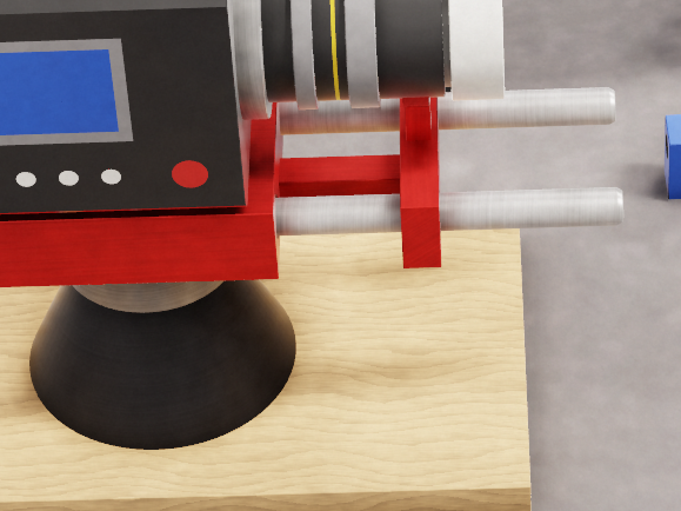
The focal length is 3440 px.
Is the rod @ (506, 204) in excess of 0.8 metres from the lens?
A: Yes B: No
A

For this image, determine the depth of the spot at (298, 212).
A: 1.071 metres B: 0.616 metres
A

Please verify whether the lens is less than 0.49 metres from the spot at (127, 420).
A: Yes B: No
B

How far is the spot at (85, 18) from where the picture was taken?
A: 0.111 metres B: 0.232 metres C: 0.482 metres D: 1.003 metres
D

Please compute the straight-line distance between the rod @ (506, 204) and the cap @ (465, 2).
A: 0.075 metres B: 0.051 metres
A

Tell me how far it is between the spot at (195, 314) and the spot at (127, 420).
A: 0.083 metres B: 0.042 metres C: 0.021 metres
B

